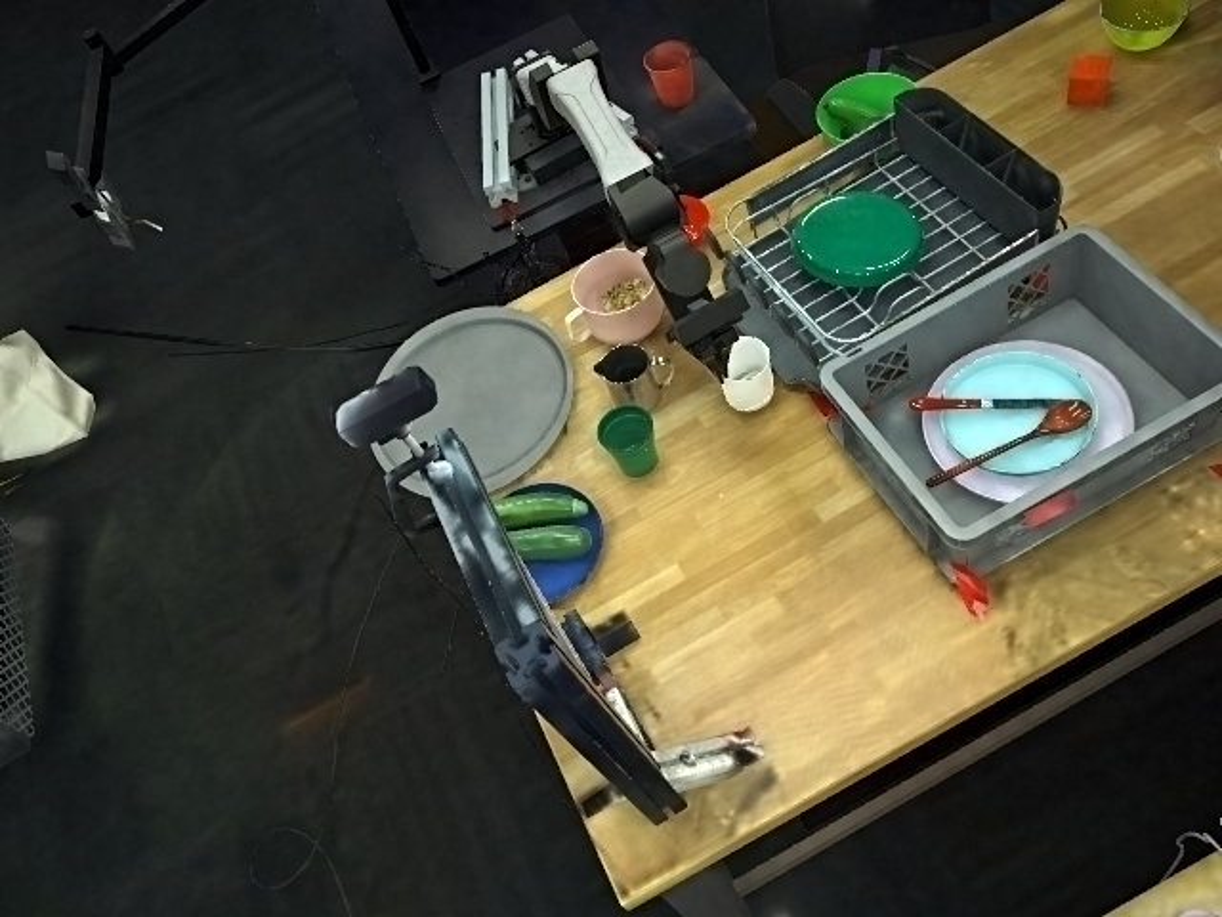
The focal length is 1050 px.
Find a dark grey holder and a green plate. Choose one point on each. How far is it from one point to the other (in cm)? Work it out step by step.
Dark grey holder: pixel (1011, 172), depth ≈ 140.4 cm
Green plate: pixel (846, 224), depth ≈ 147.1 cm
Difference across the image ≈ 21.0 cm
Depth difference = 147.1 - 140.4 = 6.7 cm
Straight-line distance = sqrt(difference across the image^2 + depth difference^2) = sqrt(21.0^2 + 6.7^2) = 22.0 cm
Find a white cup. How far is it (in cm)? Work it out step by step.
Position in the image: (745, 352)
Edges: (747, 336), (747, 410)
Apparent span = 410 - 336 = 74 px
Real span ≈ 10.0 cm
Distance = focal length * real span / apparent span = 1050 * 10.0 / 74 = 141.9 cm
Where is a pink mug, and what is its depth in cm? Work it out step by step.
Position in the image: (631, 325)
Edges: (611, 343), (620, 248)
Apparent span = sqrt((620 - 611)^2 + (343 - 248)^2) = 95 px
Real span ≈ 14.6 cm
Distance = focal length * real span / apparent span = 1050 * 14.6 / 95 = 161.4 cm
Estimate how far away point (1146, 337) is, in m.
1.304
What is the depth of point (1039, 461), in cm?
128.8
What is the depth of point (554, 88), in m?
1.323
